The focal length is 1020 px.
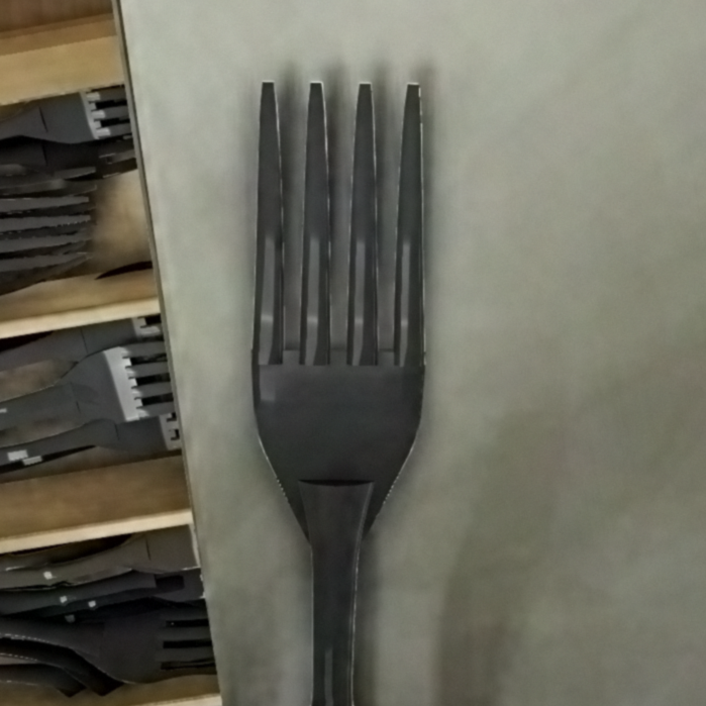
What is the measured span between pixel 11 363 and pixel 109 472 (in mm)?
54

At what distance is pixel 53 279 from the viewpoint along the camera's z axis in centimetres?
33.4

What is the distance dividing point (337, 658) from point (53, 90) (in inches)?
7.22

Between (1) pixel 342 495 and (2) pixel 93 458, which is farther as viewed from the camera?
(2) pixel 93 458

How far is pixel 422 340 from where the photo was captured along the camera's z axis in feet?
0.435

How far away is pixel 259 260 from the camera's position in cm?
12.7

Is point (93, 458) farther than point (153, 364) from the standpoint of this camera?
Yes

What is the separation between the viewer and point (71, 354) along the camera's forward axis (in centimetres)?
32.7

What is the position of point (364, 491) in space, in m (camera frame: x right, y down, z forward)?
(0.001, 0.018, 0.134)

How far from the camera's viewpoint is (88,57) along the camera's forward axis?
25.8 centimetres

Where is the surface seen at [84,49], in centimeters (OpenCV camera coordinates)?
(-7.0, -7.9, 25.8)

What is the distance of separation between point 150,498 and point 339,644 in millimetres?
204

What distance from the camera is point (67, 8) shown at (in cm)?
31.8

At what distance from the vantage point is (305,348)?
5.22 inches

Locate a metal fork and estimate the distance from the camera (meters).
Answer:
(345, 464), 0.135 meters

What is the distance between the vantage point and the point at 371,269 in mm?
128

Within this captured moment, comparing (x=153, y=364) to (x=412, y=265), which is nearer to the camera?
(x=412, y=265)
